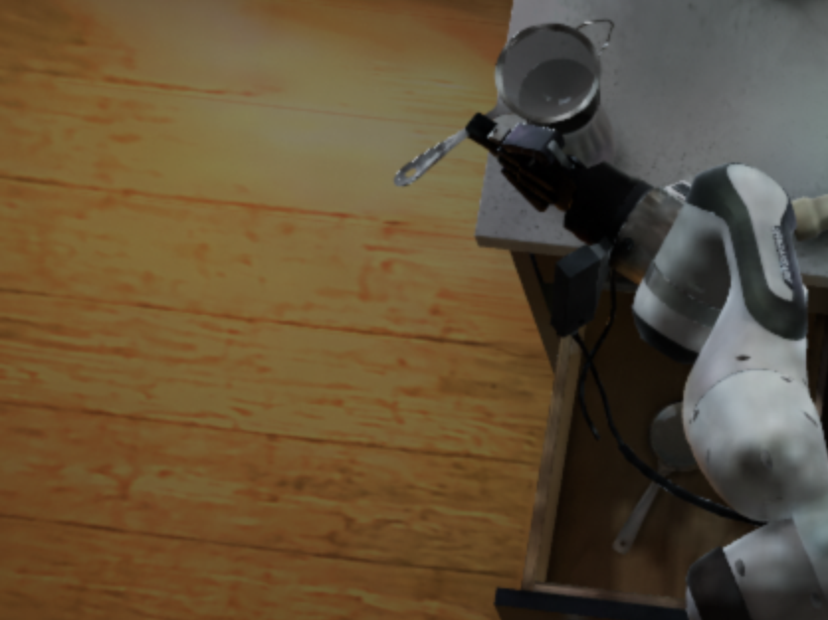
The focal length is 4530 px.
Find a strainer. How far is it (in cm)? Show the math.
Position in the image: (547, 60)
Opposite edges: (495, 67), (601, 72)
Size in the image = sqrt((601 - 495)^2 + (72 - 67)^2) = 106 px
Physical size: about 10.0 cm
Distance from the camera = focal length * physical size / size in the image = 4530 * 10.0 / 106 = 427.4 cm
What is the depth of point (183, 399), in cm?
533.5
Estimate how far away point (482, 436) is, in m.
5.300
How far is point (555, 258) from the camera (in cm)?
451.5
